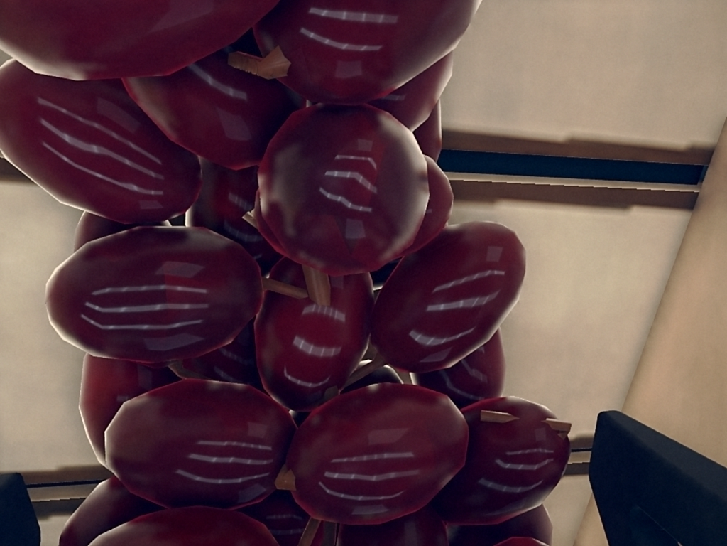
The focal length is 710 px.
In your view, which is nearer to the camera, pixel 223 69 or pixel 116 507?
pixel 223 69

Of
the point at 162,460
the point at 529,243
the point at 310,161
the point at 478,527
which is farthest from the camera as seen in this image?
the point at 529,243

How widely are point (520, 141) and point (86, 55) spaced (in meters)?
0.095

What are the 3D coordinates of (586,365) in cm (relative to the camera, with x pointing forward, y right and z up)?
(16.2, 5.1, -2.1)

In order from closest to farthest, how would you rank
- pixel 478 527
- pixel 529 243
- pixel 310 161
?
pixel 310 161, pixel 478 527, pixel 529 243

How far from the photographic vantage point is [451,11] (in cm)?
6.1

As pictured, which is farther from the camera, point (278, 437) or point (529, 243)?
point (529, 243)

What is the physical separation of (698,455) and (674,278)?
71 millimetres

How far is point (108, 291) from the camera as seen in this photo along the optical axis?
8.2 centimetres

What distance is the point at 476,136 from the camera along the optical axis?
0.129 meters

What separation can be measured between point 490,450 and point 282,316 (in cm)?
3.5

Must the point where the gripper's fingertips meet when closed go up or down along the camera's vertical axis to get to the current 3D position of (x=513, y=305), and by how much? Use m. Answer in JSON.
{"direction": "up", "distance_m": 0.026}

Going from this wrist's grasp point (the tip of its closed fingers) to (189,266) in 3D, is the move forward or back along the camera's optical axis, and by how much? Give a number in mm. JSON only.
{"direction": "back", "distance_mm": 27}

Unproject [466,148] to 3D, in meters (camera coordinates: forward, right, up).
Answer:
(0.130, 0.019, 0.023)

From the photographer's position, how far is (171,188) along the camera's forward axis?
0.086 meters

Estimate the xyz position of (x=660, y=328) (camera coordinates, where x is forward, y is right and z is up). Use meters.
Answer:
(0.158, 0.066, -0.012)

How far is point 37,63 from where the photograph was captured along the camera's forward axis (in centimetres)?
5.3

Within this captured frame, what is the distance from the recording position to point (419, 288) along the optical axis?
10.0 cm

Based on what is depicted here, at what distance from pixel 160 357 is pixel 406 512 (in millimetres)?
37

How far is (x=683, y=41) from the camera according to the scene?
130mm

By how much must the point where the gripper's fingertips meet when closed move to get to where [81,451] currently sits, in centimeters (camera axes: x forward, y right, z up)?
(2.8, -4.8, -0.4)

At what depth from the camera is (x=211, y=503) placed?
0.297 ft

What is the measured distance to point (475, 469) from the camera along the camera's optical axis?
0.100m

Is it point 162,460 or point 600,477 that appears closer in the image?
point 162,460

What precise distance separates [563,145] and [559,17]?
0.077ft

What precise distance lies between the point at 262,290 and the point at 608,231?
0.271 ft

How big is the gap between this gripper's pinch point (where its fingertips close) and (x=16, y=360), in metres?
0.059
